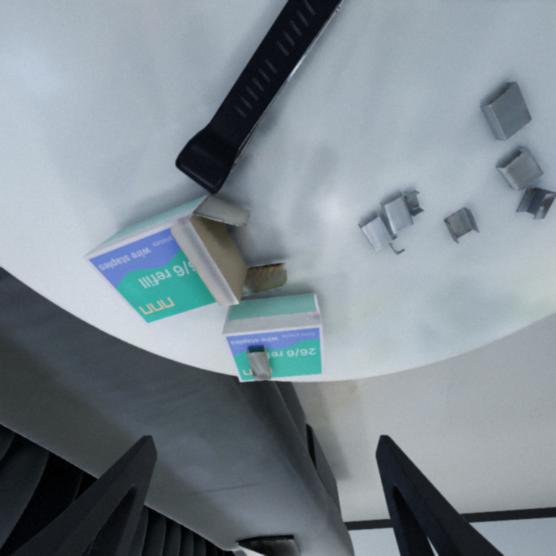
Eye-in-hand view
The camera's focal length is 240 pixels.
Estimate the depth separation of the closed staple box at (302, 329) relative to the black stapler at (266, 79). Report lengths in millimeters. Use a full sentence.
The front-to-back separation from the black stapler at (266, 79) back to the closed staple box at (302, 329) is 66 mm.
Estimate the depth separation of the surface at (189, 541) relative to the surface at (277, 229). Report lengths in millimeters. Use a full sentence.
The front-to-back separation from the surface at (277, 229) back to the surface at (189, 541) is 677 mm.
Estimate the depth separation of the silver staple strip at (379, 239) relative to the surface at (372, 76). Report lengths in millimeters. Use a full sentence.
The front-to-back separation from the surface at (372, 76) back to the silver staple strip at (379, 239) is 39 mm.
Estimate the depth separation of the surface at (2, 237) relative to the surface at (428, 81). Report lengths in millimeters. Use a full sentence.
The front-to-back separation from the surface at (428, 81) back to the surface at (2, 237) is 43 mm.
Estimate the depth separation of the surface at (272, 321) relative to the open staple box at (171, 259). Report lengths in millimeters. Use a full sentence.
The front-to-back separation from the open staple box at (171, 259) back to the surface at (272, 321) is 35 mm.
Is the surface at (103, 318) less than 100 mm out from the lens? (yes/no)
No.
